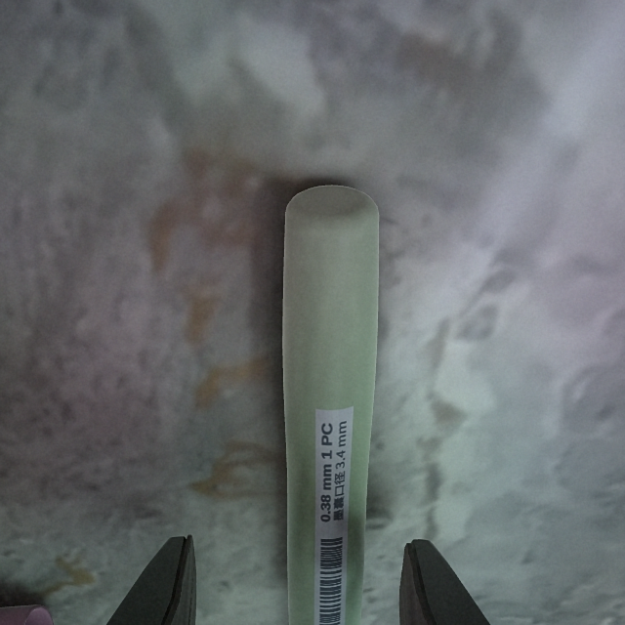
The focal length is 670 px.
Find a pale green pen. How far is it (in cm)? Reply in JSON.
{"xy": [320, 563], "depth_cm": 9.6}
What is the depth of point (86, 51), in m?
0.07
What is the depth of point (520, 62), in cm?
6.8
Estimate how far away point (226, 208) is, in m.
0.08
